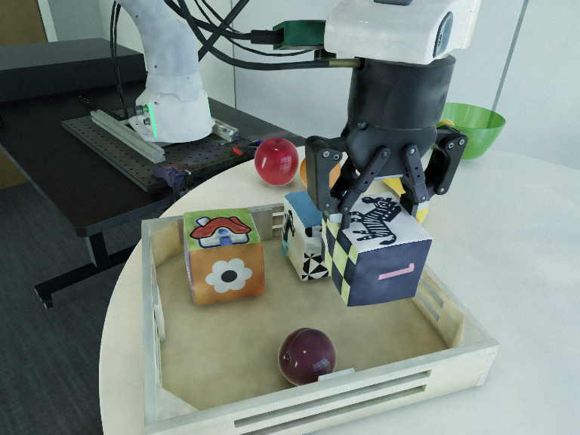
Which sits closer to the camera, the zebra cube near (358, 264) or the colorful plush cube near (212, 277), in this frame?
zebra cube

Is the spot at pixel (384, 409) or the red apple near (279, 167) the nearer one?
spot at pixel (384, 409)

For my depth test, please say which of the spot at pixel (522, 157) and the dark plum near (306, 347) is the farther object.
spot at pixel (522, 157)

